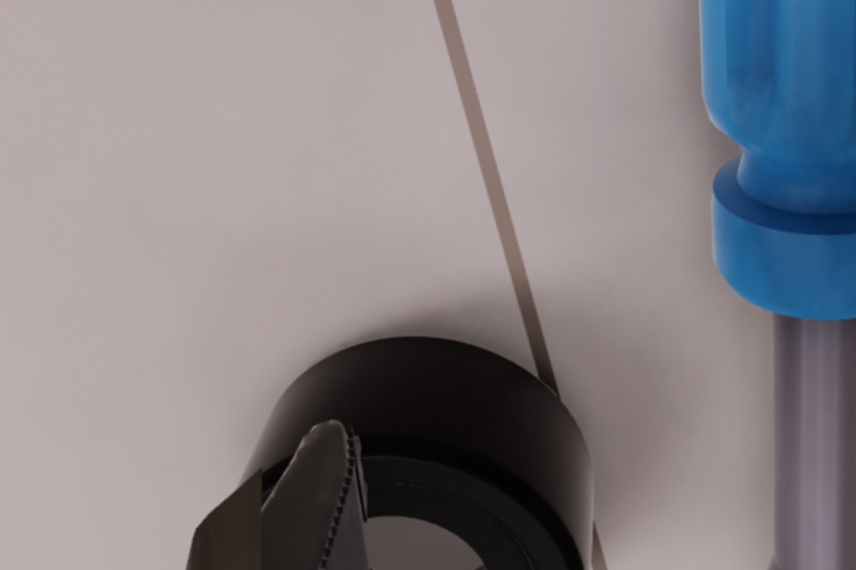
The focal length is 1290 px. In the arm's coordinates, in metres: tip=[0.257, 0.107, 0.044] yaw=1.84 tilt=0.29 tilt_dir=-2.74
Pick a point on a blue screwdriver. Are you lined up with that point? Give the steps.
Blue screwdriver: at (824, 34)
Where the gripper would land: (685, 216)
Error right in the image ≈ 0.011 m
Error up in the image ≈ 0.032 m
Image right, in the arm's axes = (cos(yaw), sin(yaw)) = (cos(1.84), sin(1.84)) = (-0.266, 0.964)
Image up, in the arm's axes = (-sin(yaw), cos(yaw)) = (-0.964, -0.266)
Move = error right × image right + error up × image up = 0.011 × (-0.266, 0.964) + 0.032 × (-0.964, -0.266) = (-0.034, 0.002) m
Goal = tip + move = (0.257, 0.107) + (-0.034, 0.002) = (0.223, 0.109) m
Distance to move = √((-0.034)² + 0.002²) = 0.034 m
Lined up (within 0.02 m)? 0.034 ≥ 0.02, so no
